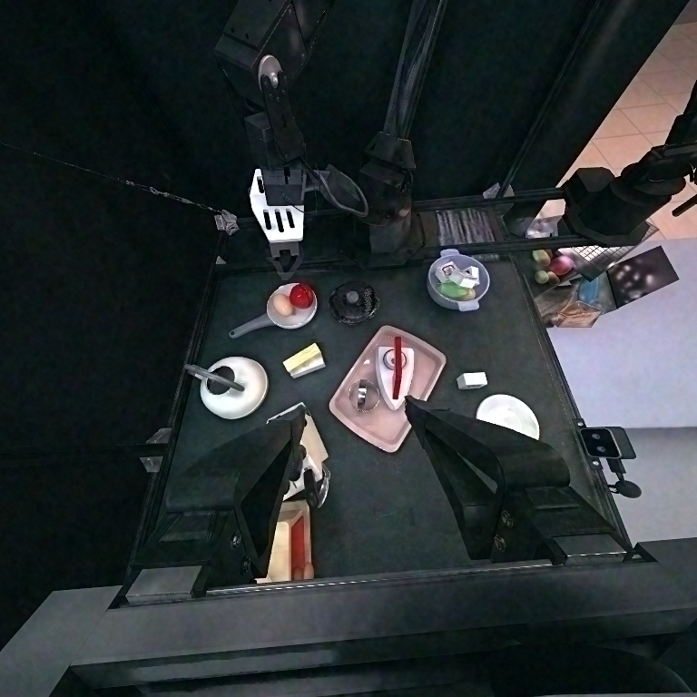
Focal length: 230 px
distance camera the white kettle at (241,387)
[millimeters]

384 mm

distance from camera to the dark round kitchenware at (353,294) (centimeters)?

50 cm

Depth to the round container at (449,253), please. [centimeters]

48 cm

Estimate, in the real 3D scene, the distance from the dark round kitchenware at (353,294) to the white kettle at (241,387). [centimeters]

29 cm

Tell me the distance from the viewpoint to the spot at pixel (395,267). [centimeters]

51 cm

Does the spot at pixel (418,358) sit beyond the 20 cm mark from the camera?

yep

